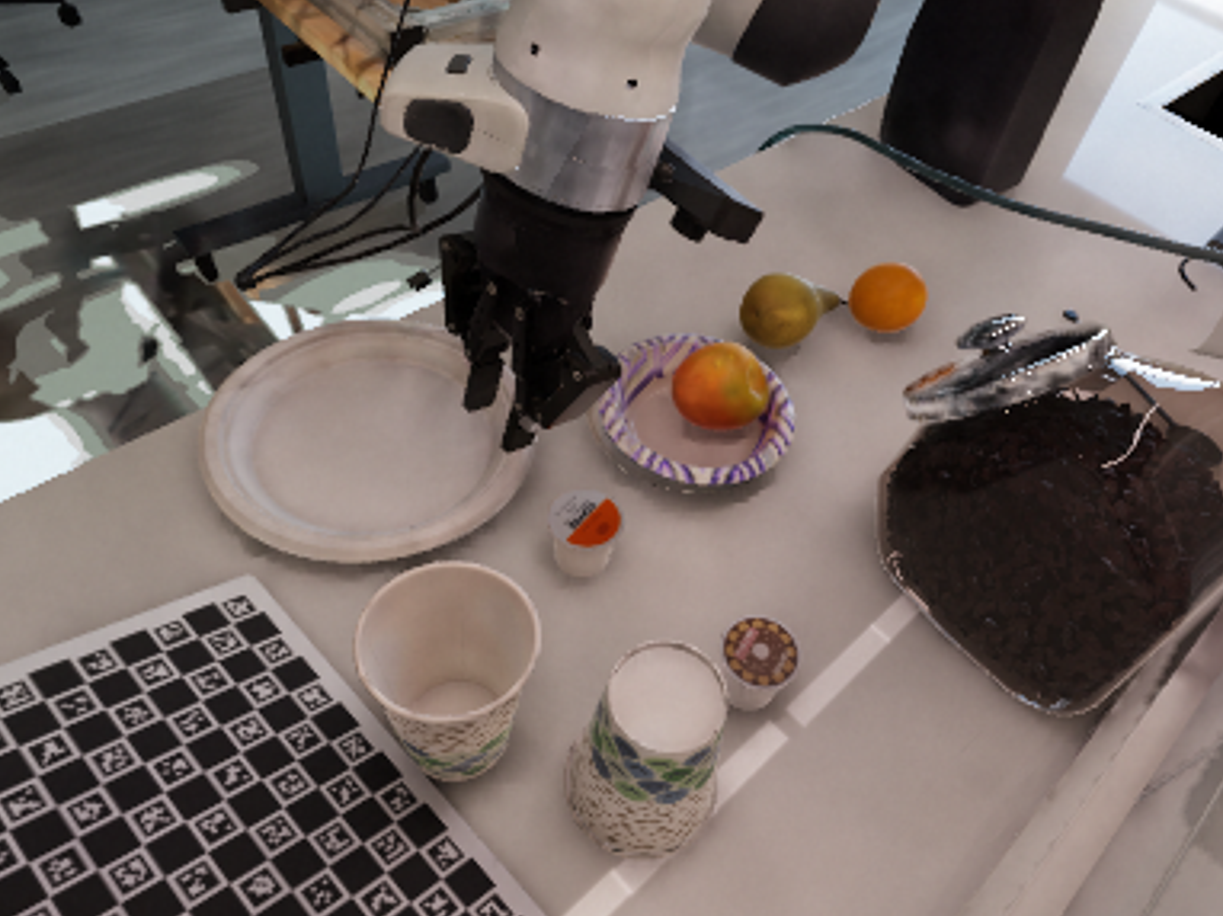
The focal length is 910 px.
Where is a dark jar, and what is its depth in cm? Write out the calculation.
Pixel: (968, 510)
Opposite edges: (944, 632), (1203, 373)
Size in pixels = √((1203 − 944)² + (632 − 373)²) = 366 px
Actual size ≈ 22.0 cm
Distance from the camera = focal length × actual size / size in pixels = 910 × 22.0 / 366 = 54.7 cm
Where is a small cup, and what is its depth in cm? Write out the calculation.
Pixel: (769, 654)
Opposite edges: (760, 614), (760, 707)
Size in pixels = 707 − 614 = 93 px
Actual size ≈ 5.5 cm
Distance from the camera = focal length × actual size / size in pixels = 910 × 5.5 / 93 = 53.8 cm
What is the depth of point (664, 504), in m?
0.659
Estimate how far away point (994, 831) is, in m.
0.541
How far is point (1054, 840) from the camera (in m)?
0.439
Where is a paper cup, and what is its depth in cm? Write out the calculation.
Pixel: (424, 674)
Opposite edges: (406, 750), (476, 564)
Size in pixels = √((476 − 406)² + (750 − 564)²) = 199 px
Actual size ≈ 10.4 cm
Distance from the camera = focal length × actual size / size in pixels = 910 × 10.4 / 199 = 47.6 cm
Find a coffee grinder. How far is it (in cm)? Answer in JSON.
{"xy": [962, 94], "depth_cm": 89.3}
